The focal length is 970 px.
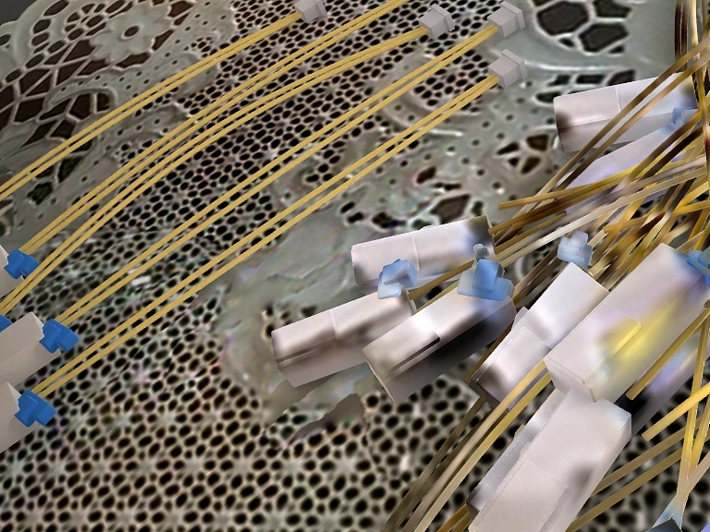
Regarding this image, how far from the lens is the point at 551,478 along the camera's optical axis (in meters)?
0.148

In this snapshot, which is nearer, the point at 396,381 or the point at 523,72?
the point at 396,381

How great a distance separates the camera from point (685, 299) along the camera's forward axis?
0.520 ft

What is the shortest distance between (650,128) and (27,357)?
15.3 centimetres

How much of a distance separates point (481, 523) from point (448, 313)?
0.054m

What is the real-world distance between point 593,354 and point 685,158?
0.062m

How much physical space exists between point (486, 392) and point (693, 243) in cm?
4.6

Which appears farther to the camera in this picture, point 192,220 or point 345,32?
point 345,32

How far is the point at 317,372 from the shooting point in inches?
8.03

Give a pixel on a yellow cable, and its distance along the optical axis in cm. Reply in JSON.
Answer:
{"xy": [307, 9], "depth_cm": 28.7}

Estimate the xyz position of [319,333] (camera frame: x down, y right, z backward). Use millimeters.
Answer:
(14, -7, -200)

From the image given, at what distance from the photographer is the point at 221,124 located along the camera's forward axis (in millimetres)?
260

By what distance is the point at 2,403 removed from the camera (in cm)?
22.0

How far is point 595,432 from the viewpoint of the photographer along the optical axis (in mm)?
152

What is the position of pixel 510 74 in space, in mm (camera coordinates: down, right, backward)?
(-48, 39, -242)

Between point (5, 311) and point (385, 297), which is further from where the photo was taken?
point (5, 311)

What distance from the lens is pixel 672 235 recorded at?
0.191 metres

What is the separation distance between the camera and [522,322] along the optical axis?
0.596 ft
